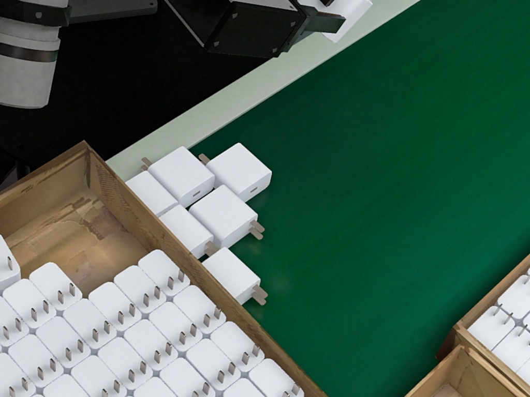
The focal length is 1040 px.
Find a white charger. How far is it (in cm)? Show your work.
Location: (148, 335)
Edge pixels: (139, 355), (164, 337)
Size in pixels = √((164 − 139)² + (355 − 337)²) = 31 px
Real size ≈ 2.8 cm
Distance = focal length × real size / size in pixels = 1040 × 2.8 / 31 = 93.9 cm
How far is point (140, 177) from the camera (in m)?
1.05
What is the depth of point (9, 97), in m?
0.69
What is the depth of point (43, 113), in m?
1.61
